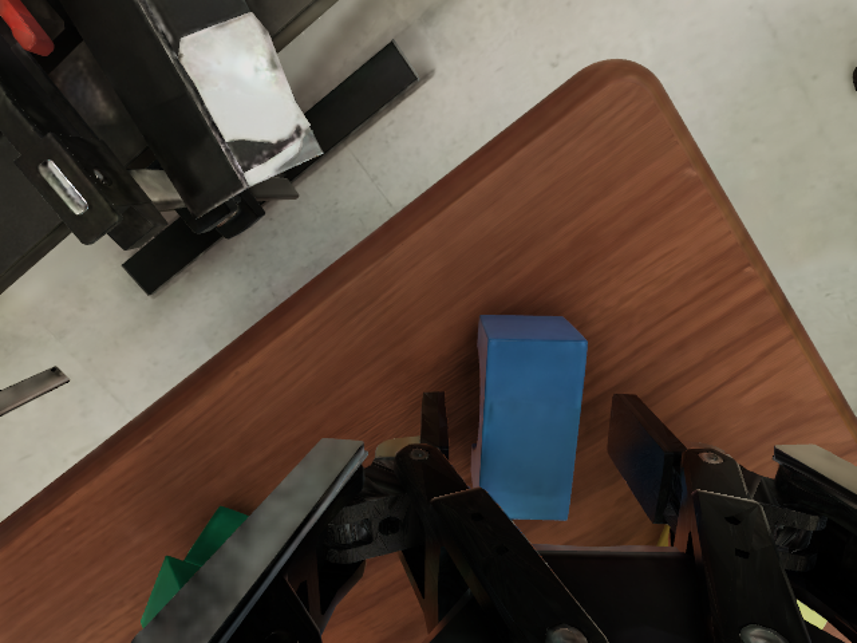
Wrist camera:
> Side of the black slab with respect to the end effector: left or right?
left
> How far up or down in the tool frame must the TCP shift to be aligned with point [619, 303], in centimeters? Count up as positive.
3.5
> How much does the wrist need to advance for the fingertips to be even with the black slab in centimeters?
4.4
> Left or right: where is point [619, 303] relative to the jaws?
right
